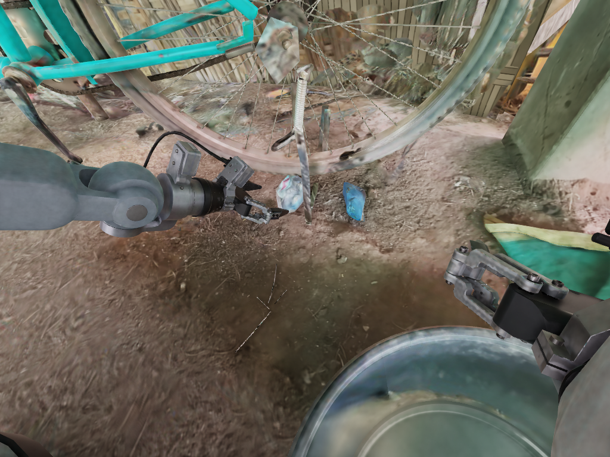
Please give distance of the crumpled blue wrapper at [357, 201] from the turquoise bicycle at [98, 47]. Straight line: 0.507 metres.
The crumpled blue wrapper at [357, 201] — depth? The camera is 0.636 metres from the crumpled blue wrapper at [357, 201].
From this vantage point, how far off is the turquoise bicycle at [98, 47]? The turquoise bicycle at [98, 47] sits about 0.448 metres away.
